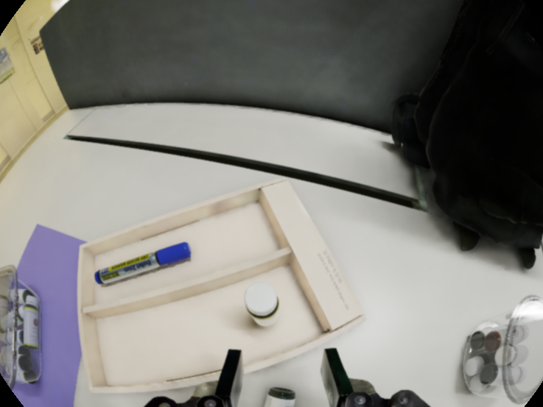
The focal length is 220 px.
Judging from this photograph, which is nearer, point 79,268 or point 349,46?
point 79,268

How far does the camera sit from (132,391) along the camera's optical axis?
0.393 feet

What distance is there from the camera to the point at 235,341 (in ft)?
0.588

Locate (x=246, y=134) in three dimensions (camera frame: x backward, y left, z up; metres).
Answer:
(-0.371, 0.044, 0.120)

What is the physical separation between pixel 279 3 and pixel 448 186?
1.195ft

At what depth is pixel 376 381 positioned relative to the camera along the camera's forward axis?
0.481 ft

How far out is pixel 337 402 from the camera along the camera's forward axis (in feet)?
0.228

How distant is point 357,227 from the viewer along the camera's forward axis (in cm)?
25.3

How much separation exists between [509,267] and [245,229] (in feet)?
1.353

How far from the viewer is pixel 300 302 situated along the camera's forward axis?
202 mm

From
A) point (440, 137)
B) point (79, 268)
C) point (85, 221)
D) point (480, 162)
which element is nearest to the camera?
point (480, 162)

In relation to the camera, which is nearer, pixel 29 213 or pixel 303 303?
pixel 303 303

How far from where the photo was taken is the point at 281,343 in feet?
0.582

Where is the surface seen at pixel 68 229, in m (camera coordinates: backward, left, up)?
(-0.258, 0.339, -0.042)

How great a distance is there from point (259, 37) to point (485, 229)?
45.7cm

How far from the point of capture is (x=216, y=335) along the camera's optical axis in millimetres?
182

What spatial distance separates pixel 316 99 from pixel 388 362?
416 millimetres

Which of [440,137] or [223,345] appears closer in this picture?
[223,345]

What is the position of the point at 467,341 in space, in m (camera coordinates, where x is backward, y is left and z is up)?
(-0.149, -0.228, -0.162)

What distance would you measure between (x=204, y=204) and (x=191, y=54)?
0.340 m

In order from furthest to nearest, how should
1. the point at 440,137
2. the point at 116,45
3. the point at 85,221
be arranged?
the point at 116,45 > the point at 85,221 > the point at 440,137

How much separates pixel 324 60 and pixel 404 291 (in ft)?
1.181

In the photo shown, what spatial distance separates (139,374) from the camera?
0.488ft
